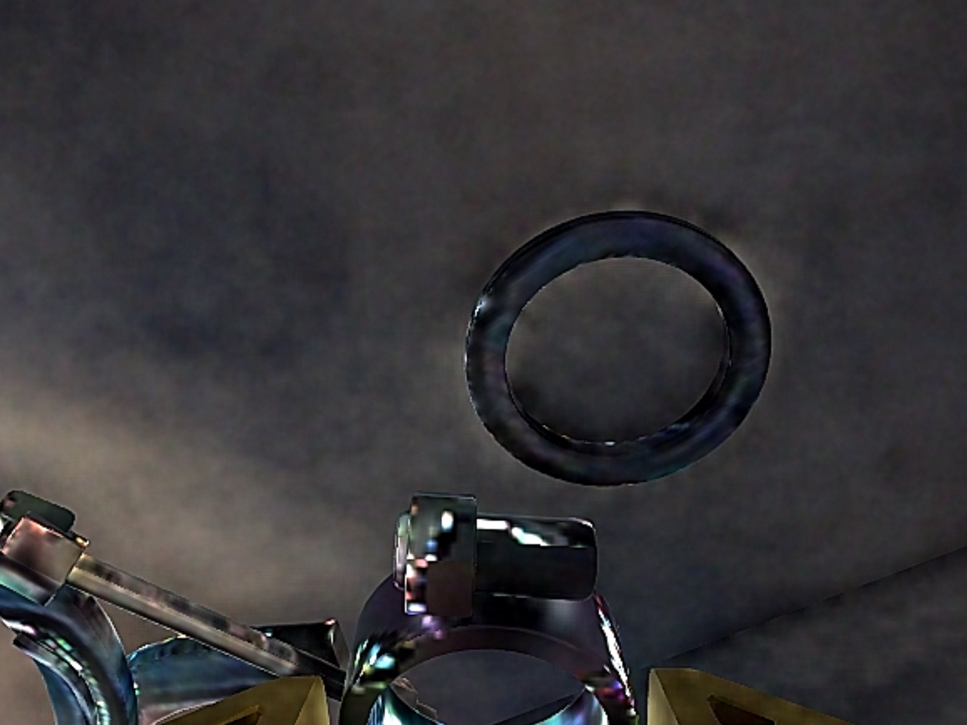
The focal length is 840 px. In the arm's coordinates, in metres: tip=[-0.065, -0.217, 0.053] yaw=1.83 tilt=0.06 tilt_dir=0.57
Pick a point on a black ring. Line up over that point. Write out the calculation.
Black ring: pixel (583, 464)
Spot straight below the gripper: (475, 425)
Error right in the image ~ 0.017 m
Error up in the image ~ -0.006 m
Image right, in the arm's axes = (cos(yaw), sin(yaw)) = (cos(1.83), sin(1.83)) = (-0.256, 0.967)
Image up, in the arm's axes = (-sin(yaw), cos(yaw)) = (-0.967, -0.256)
Move = error right * image right + error up * image up = 0.017 * (-0.256, 0.967) + (-0.006) * (-0.967, -0.256) = (0.001, 0.018) m
Target = tip + move = (-0.065, -0.217) + (0.001, 0.018) = (-0.064, -0.199) m
Length of the move = sqrt(0.001**2 + 0.018**2) = 0.018 m
Already lined up (within 0.02 m)? 0.018 < 0.02, so yes
